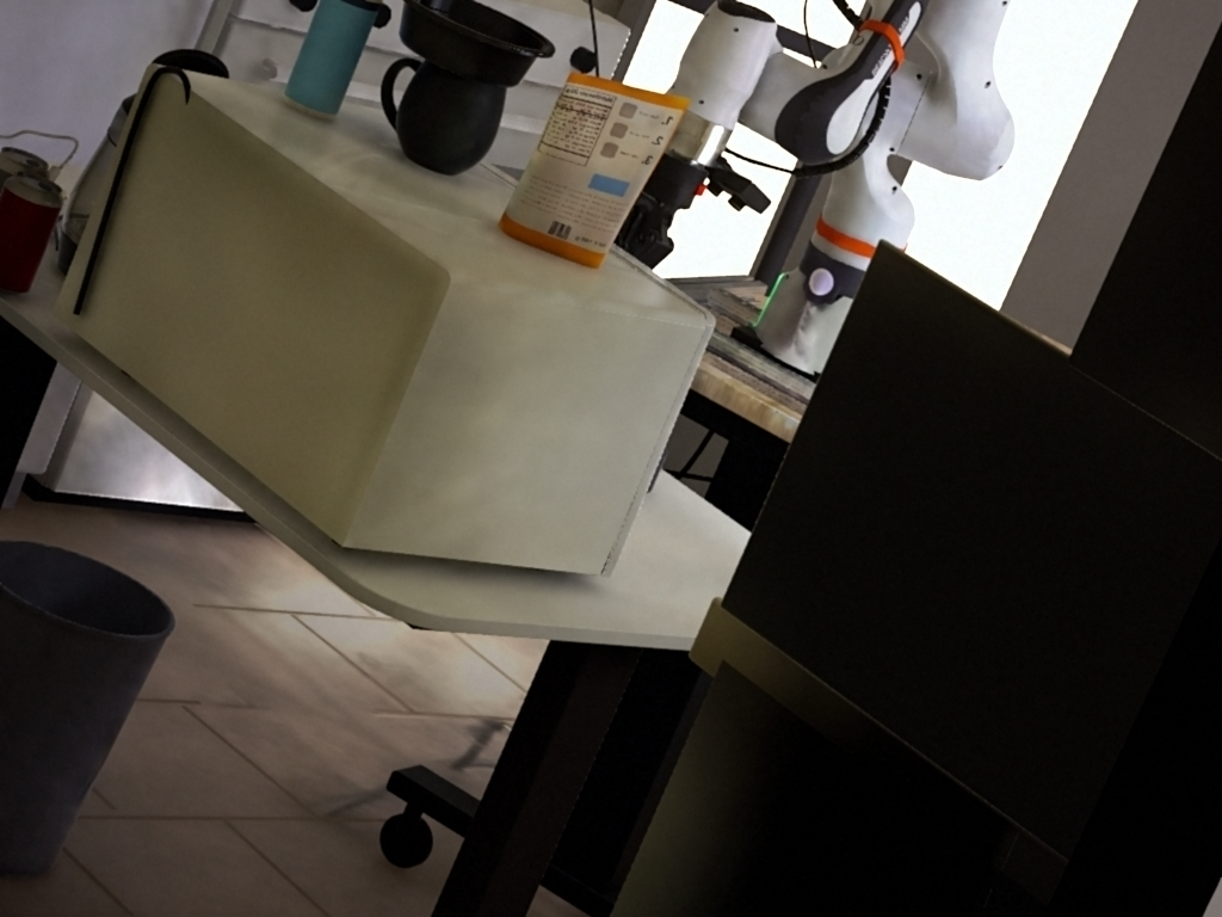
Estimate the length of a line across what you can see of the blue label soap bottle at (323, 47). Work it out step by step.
Physical size ~ 6.0 cm
Opposite edges: (304, 40), (357, 62)
Size in the image = sqrt((357 - 304)**2 + (62 - 40)**2) = 57 px
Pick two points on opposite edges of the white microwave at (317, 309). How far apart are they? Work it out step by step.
Physical size ~ 64.4 cm
Opposite edges: (89, 216), (663, 451)
Size in the image = sqrt((663 - 89)**2 + (451 - 216)**2) = 620 px
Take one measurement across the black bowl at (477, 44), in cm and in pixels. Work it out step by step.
Physical size ~ 14.6 cm
Opposite edges: (402, 9), (532, 65)
Size in the image = sqrt((532 - 402)**2 + (65 - 9)**2) = 142 px
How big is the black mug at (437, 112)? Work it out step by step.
Physical size ~ 10.7 cm
Opposite edges: (419, 165), (452, 71)
Size in the image = sqrt((452 - 419)**2 + (165 - 71)**2) = 100 px
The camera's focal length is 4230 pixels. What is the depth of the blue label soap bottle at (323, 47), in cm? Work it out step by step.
Depth = focal length * physical size / size in the image = 4230 * 6.0 / 57 = 445.3 cm
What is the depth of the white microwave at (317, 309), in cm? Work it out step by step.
Depth = focal length * physical size / size in the image = 4230 * 64.4 / 620 = 439.4 cm
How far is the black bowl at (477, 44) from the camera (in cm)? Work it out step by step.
Depth = focal length * physical size / size in the image = 4230 * 14.6 / 142 = 434.9 cm
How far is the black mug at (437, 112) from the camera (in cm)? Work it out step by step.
Depth = focal length * physical size / size in the image = 4230 * 10.7 / 100 = 452.6 cm
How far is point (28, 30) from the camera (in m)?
5.75
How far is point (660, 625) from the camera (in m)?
4.33
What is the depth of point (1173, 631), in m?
3.40
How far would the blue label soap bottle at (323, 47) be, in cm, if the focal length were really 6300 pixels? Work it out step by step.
Depth = focal length * physical size / size in the image = 6300 * 6.0 / 57 = 663.2 cm
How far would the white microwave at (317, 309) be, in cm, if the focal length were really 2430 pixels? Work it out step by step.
Depth = focal length * physical size / size in the image = 2430 * 64.4 / 620 = 252.4 cm
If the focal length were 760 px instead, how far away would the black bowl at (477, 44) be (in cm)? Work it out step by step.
Depth = focal length * physical size / size in the image = 760 * 14.6 / 142 = 78.1 cm
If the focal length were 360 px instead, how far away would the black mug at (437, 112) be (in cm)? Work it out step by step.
Depth = focal length * physical size / size in the image = 360 * 10.7 / 100 = 38.5 cm
